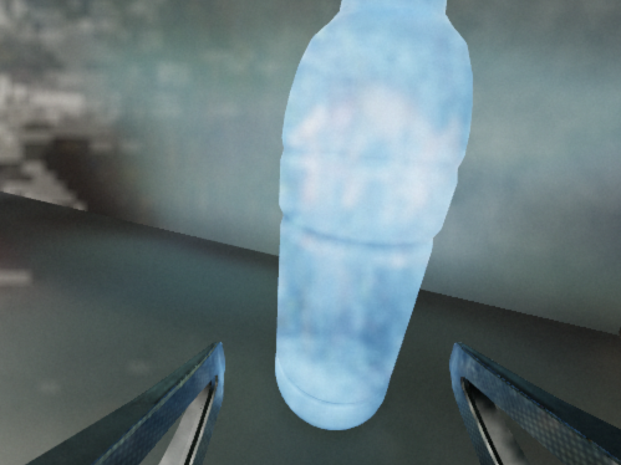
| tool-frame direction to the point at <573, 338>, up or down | down |
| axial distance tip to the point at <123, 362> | 5.3 cm |
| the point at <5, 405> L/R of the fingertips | left |
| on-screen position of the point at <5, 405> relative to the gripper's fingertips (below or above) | below |
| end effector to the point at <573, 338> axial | 11.0 cm |
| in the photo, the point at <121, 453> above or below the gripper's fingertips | below |
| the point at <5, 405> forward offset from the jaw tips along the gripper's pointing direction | 2.1 cm |
